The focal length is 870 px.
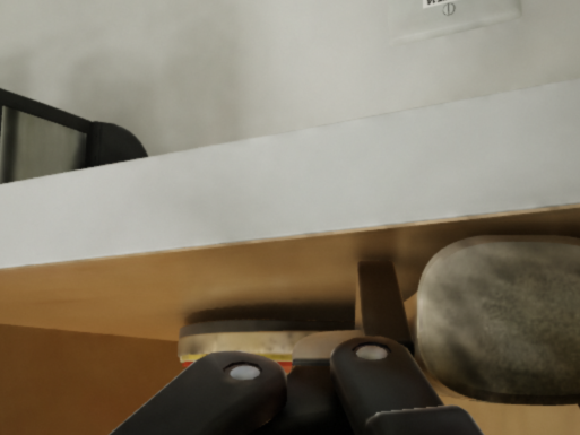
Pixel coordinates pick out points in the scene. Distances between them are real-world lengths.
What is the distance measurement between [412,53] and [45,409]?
0.932ft

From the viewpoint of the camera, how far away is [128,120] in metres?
0.595

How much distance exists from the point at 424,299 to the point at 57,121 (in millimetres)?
415

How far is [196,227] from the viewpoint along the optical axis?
0.155 m

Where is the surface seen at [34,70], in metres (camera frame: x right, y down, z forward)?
(-0.194, -0.111, 0.656)

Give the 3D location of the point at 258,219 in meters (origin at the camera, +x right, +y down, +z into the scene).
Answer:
(-0.005, 0.000, 0.148)

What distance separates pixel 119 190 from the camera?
0.547 ft

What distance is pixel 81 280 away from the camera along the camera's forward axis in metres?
0.195

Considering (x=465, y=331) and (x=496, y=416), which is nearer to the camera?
(x=465, y=331)

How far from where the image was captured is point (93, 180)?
0.171 metres

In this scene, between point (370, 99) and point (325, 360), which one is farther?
point (370, 99)

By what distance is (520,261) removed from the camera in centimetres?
13.1

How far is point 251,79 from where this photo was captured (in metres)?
0.545

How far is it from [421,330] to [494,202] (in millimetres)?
22

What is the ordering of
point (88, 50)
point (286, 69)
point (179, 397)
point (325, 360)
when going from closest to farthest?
point (179, 397), point (325, 360), point (286, 69), point (88, 50)

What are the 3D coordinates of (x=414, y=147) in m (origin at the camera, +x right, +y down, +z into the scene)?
(0.019, -0.011, 0.135)

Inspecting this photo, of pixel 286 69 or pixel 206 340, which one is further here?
pixel 286 69

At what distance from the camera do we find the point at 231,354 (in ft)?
0.407

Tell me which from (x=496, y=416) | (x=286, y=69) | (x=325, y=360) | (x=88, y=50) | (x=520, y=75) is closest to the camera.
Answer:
(x=325, y=360)

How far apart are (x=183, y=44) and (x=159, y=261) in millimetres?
433

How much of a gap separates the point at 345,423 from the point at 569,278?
1.60 inches

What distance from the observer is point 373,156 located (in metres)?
0.139

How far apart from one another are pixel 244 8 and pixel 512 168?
454mm
